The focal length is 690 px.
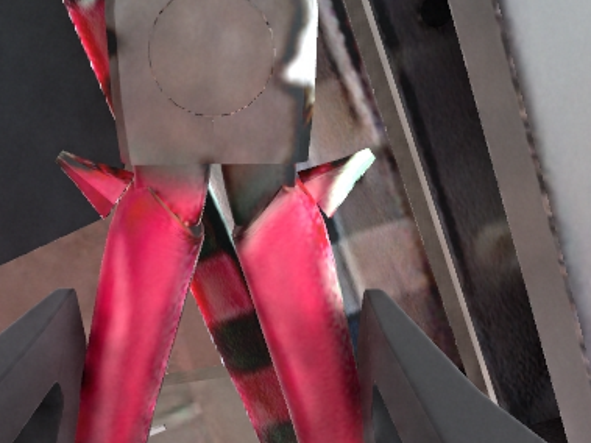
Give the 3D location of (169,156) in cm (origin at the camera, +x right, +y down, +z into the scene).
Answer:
(-1.8, -0.9, 9.5)

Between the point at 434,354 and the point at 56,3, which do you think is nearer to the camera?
the point at 434,354

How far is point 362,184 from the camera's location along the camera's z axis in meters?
0.253

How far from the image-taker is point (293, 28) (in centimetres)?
9.2

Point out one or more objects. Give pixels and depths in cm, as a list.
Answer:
- red handled pliers (180, 113): 9.4 cm

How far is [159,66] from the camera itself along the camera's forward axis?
0.091m

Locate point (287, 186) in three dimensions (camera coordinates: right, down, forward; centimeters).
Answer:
(-0.1, -0.5, 9.9)

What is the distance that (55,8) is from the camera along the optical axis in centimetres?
52.3

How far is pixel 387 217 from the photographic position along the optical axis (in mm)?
257

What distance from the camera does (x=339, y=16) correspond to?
236mm

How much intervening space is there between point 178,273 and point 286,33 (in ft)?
0.124

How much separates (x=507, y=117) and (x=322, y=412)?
0.081 meters

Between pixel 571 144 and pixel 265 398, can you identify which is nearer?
pixel 571 144

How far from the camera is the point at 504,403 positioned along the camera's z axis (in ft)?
0.816

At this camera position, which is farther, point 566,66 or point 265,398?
point 265,398

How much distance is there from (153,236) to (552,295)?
10.9 cm

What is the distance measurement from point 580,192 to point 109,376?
0.105 metres

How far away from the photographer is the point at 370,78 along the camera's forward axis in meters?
0.245
